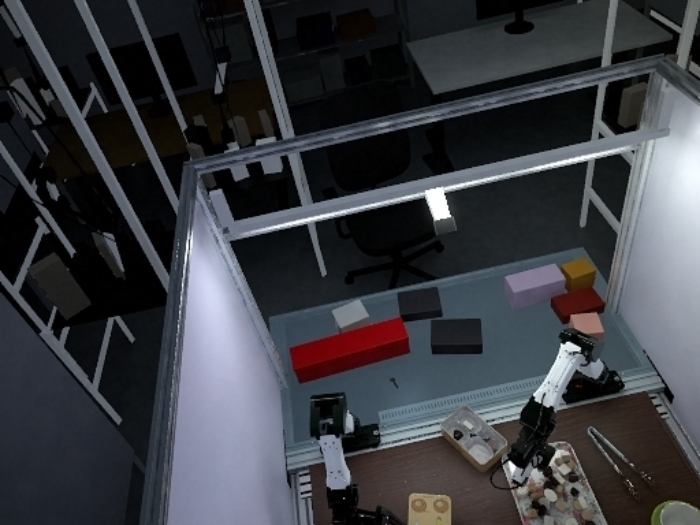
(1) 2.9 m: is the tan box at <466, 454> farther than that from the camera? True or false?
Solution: false
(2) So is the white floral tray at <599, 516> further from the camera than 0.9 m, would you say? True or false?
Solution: true
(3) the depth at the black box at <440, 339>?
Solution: 2.1 m
